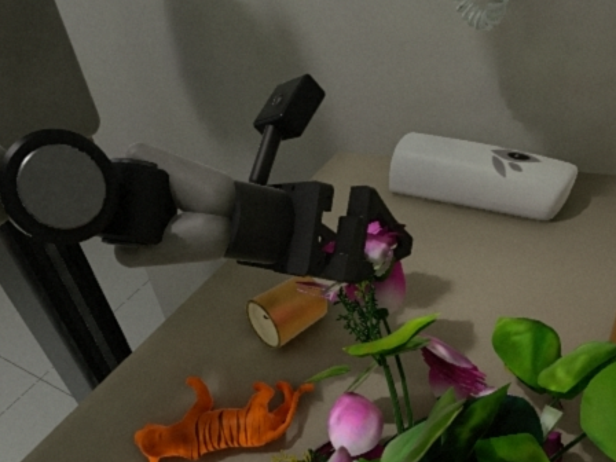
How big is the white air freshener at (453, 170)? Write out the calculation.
True size ≈ 19.9 cm
Opposite edges: (391, 159), (569, 192)
Size in pixels = √((569 - 391)² + (192 - 159)²) = 181 px
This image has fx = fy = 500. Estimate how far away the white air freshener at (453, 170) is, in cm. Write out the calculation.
Distance from the camera = focal length × true size / size in pixels = 500 × 19.9 / 181 = 55.0 cm
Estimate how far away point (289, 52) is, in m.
0.724
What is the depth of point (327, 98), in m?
0.736
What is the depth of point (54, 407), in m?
1.581
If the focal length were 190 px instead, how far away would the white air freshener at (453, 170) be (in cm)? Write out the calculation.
Distance from the camera = focal length × true size / size in pixels = 190 × 19.9 / 181 = 20.9 cm
